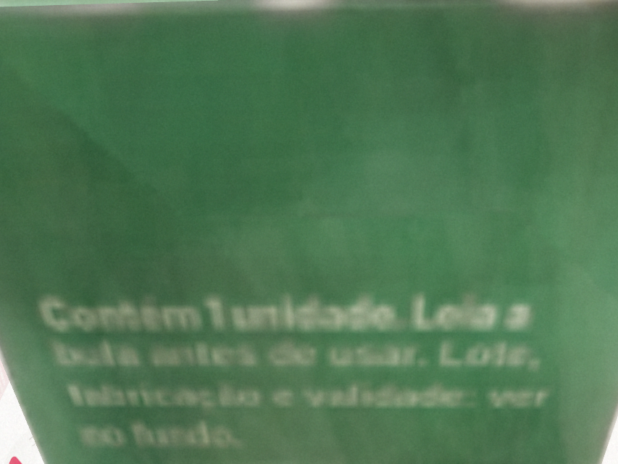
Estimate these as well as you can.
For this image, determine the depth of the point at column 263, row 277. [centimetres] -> 3.6 centimetres.
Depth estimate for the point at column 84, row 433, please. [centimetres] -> 4.4 centimetres.
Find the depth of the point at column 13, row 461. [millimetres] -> 400 millimetres.
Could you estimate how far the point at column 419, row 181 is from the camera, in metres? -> 0.032 metres.
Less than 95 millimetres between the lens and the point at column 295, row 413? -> Yep.
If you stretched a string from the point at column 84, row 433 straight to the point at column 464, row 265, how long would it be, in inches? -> 0.9 inches.
